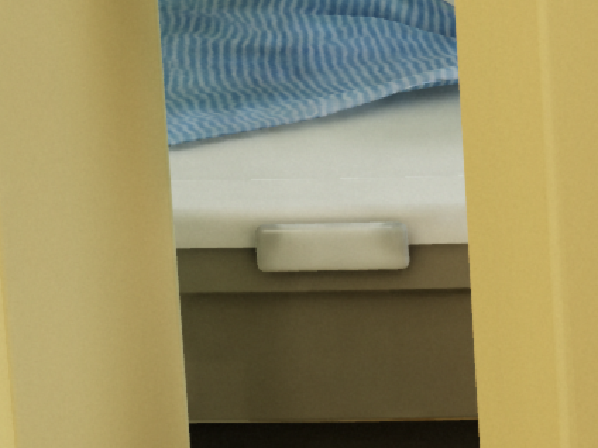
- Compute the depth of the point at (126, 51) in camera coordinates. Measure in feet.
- ~8.1 ft
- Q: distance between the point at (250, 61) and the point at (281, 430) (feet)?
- ~0.7 ft
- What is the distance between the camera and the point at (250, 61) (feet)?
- ~10.0 ft
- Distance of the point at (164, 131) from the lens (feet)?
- ~8.2 ft
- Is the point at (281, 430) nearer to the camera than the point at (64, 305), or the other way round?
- The point at (64, 305)
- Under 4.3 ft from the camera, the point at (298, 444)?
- No
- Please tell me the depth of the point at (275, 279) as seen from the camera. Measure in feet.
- ~9.3 ft
